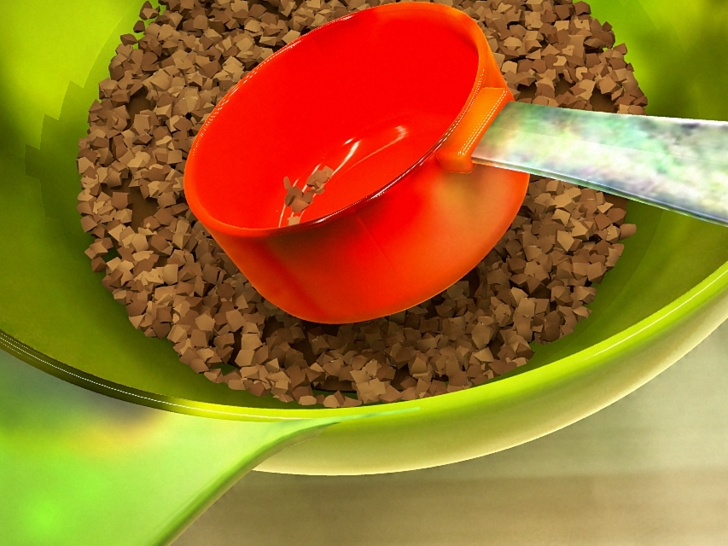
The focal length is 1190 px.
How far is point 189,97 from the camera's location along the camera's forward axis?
0.894ft

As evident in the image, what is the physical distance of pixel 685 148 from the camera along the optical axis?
0.184m

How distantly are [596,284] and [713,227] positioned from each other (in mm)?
28

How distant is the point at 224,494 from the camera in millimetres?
252

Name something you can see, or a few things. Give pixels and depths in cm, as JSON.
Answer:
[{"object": "measuring cup", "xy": [414, 148], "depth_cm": 26.1}]

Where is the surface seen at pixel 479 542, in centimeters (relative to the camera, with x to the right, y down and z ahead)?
(2.4, 5.6, 24.5)

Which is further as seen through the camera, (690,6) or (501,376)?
(690,6)

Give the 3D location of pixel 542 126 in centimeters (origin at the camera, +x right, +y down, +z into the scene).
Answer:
(3.0, -2.5, 20.0)

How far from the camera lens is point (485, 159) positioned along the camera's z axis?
0.201 m

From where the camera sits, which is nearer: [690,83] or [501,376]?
[501,376]

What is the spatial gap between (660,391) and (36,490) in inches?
5.60

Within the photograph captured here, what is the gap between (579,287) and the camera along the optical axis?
247 millimetres

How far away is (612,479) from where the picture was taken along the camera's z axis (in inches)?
9.80

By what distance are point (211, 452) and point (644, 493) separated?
4.60 inches

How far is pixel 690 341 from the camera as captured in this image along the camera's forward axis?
0.595 feet

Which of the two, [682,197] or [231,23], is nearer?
[682,197]

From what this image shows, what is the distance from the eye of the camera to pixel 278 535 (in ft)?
0.813
